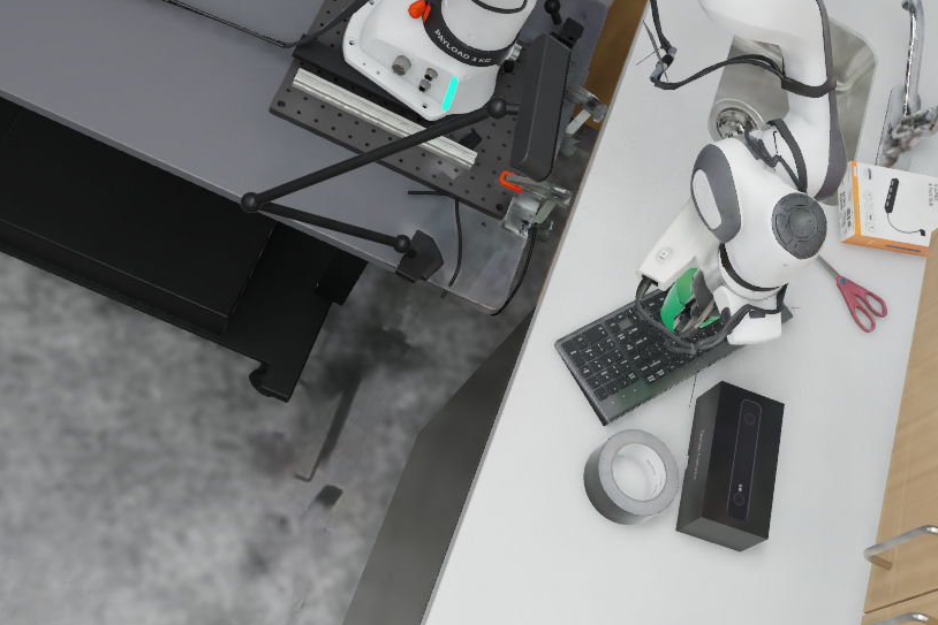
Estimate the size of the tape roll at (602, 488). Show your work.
Physical size ≈ 12.6 cm
Edge pixels: (591, 504), (670, 451)
Apparent size = √((670 - 591)² + (504 - 451)²) = 95 px
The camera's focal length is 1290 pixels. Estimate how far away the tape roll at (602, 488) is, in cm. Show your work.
Distance from the camera = focal length · physical size / apparent size = 1290 · 12.6 / 95 = 171.1 cm
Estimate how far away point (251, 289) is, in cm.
244.4
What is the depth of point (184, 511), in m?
2.328
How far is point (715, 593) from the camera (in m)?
1.715
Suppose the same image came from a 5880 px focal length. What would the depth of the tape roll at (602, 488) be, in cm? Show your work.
Distance from the camera = focal length · physical size / apparent size = 5880 · 12.6 / 95 = 779.9 cm
